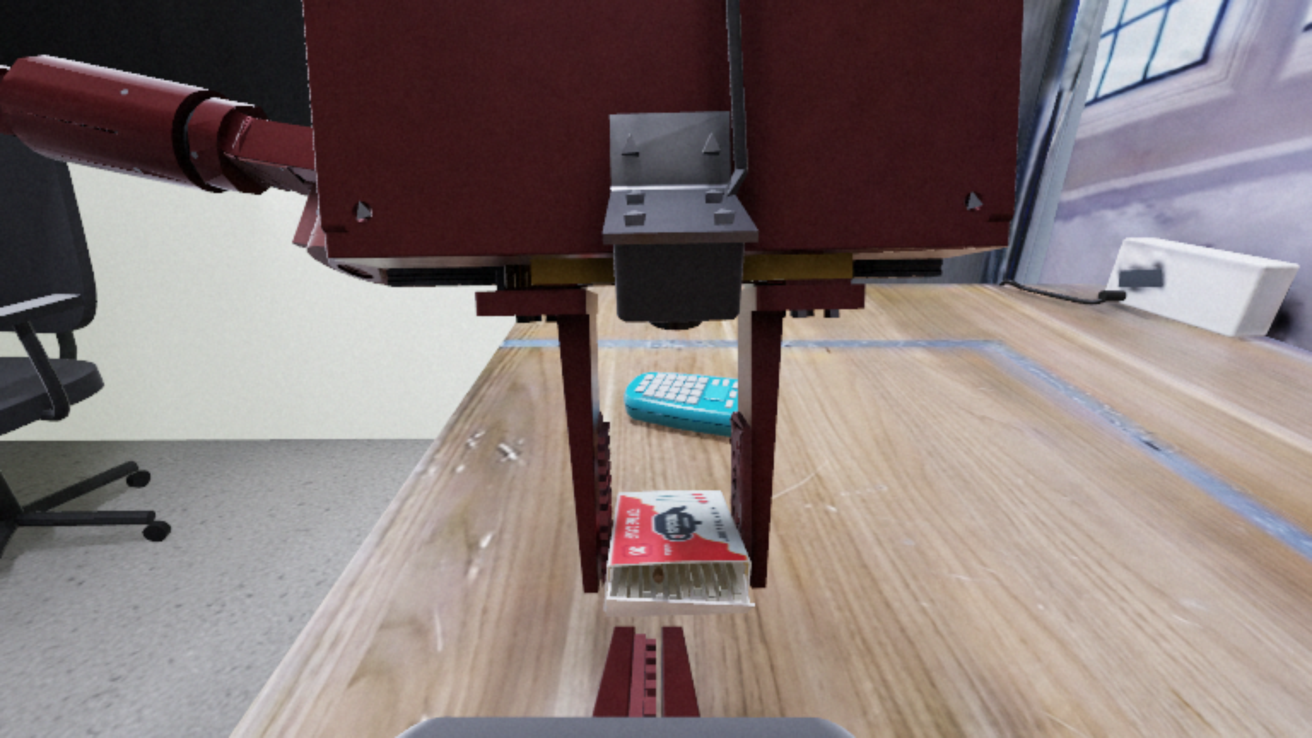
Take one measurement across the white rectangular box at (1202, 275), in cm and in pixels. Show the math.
Physical size ~ 8.0 cm
Opposite edges: (1193, 326), (1208, 248)
Size in pixels = sqrt((1208 - 1193)**2 + (326 - 248)**2) = 79 px
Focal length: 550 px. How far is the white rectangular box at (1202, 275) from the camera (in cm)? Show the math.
Depth = focal length * physical size / size in pixels = 550 * 8.0 / 79 = 55.7 cm
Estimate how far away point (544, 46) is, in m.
0.12
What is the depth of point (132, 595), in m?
1.36
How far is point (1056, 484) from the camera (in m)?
0.32
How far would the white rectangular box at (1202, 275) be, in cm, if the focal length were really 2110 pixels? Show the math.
Depth = focal length * physical size / size in pixels = 2110 * 8.0 / 79 = 213.7 cm
